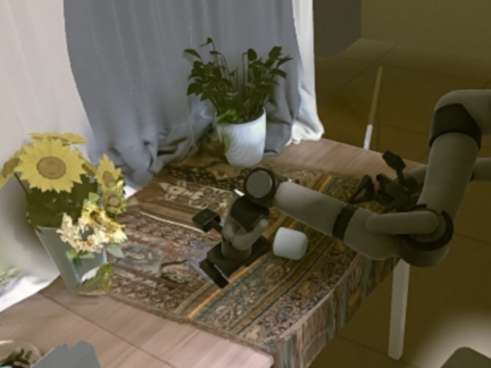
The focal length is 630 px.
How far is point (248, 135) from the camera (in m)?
1.820
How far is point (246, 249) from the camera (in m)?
1.166
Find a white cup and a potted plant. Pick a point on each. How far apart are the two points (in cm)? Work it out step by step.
White cup: pixel (296, 243), depth: about 149.7 cm
Potted plant: pixel (248, 149), depth: about 185.1 cm
Offset across the image: about 30.4 cm
Depth offset = 185.1 - 149.7 = 35.4 cm
Total distance = sqrt(offset across the image^2 + depth offset^2) = sqrt(30.4^2 + 35.4^2) = 46.7 cm
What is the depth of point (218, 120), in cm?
176.8
